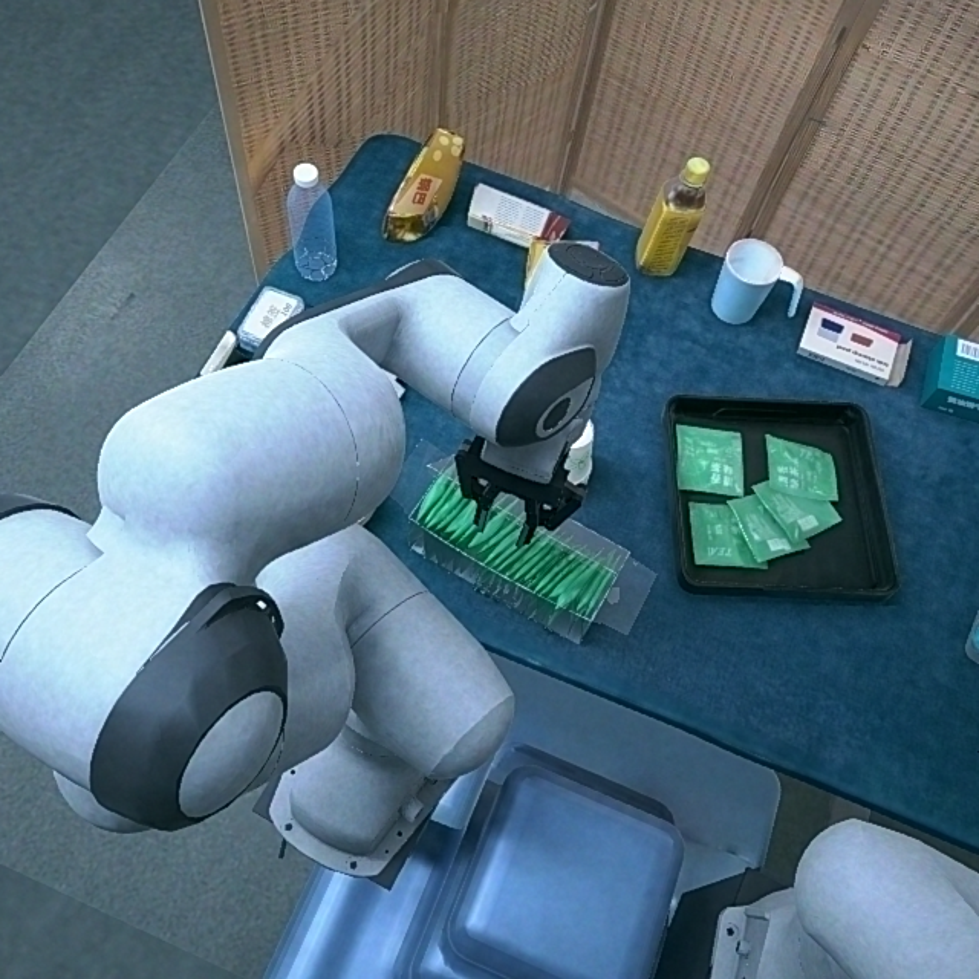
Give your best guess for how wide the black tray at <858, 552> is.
I'd say 0.9 feet.
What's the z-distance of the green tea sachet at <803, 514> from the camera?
I'd say 4.1 feet.
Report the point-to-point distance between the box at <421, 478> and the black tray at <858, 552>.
It comes to 1.9 feet.
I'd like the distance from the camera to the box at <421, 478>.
Its depth is about 3.8 feet.
